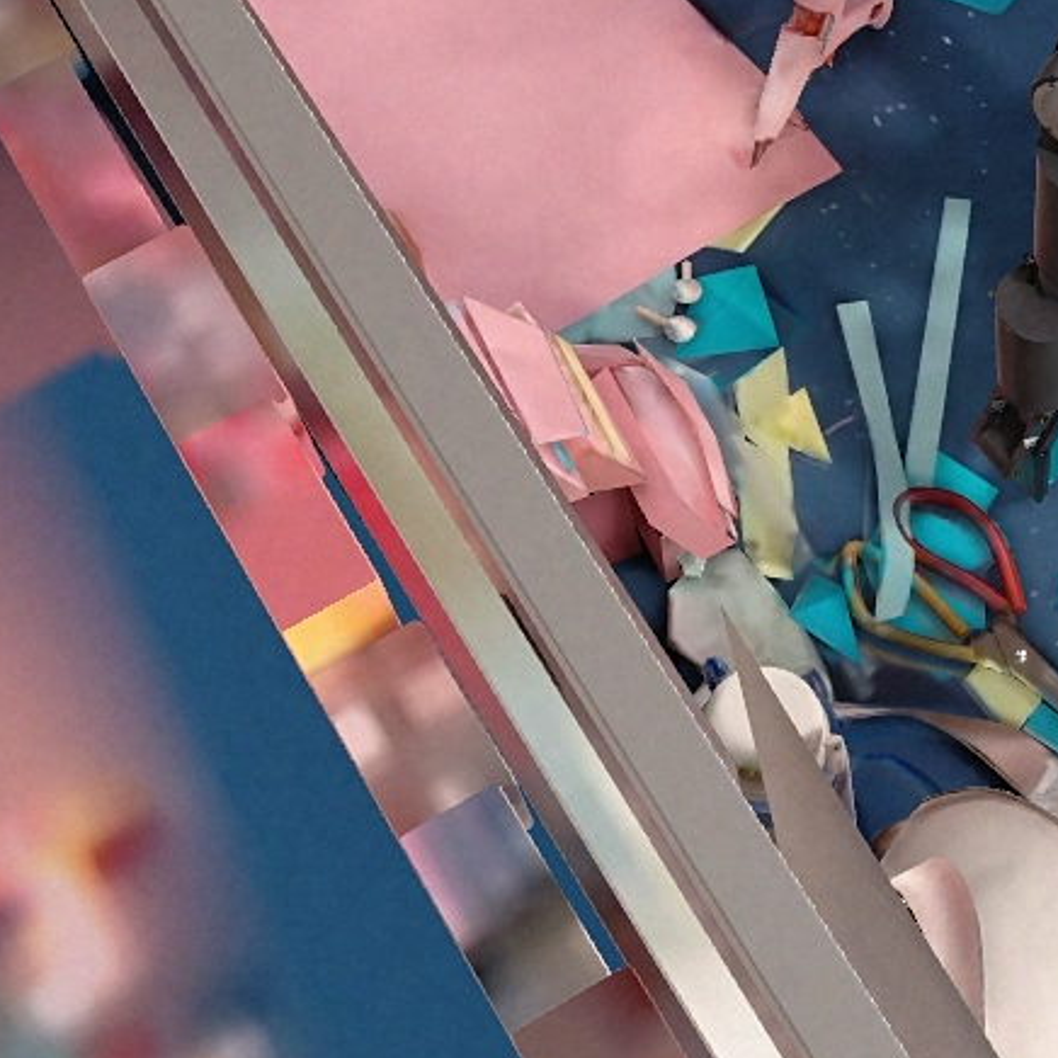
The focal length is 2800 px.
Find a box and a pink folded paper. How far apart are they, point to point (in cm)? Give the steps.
Box: pixel (525, 935), depth ≈ 142.6 cm
Pink folded paper: pixel (666, 440), depth ≈ 155.4 cm
Gap across the image ≈ 26.5 cm
Depth gap = 155.4 - 142.6 = 12.8 cm
Total distance = √(gap across the image² + depth gap²) = √(26.5² + 12.8²) = 29.4 cm
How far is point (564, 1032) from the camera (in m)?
1.38
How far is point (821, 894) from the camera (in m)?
1.05
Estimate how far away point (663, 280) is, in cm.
170.7
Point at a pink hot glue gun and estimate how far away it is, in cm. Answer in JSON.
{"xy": [816, 32], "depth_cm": 169.5}
